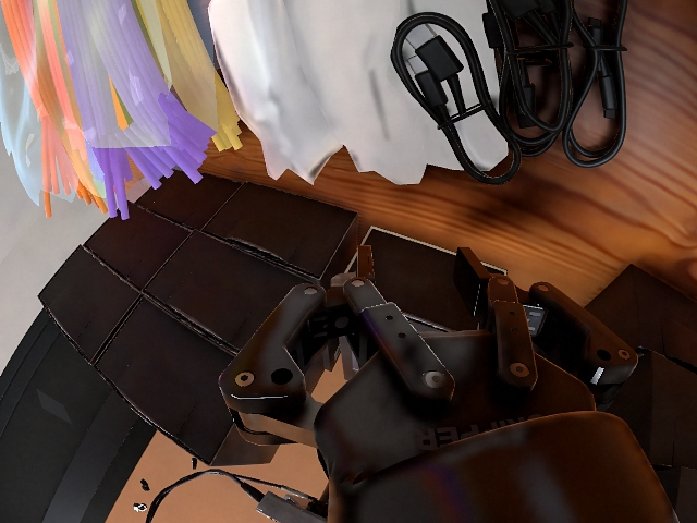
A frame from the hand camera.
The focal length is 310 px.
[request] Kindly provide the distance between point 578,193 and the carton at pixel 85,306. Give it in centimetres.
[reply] 31.6
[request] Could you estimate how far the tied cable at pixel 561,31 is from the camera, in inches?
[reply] 2.7
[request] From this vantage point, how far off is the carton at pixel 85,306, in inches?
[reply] 6.5
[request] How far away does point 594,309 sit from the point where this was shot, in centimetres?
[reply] 16.3
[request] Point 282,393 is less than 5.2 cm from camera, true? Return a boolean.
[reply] False
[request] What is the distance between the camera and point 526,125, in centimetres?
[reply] 11.1
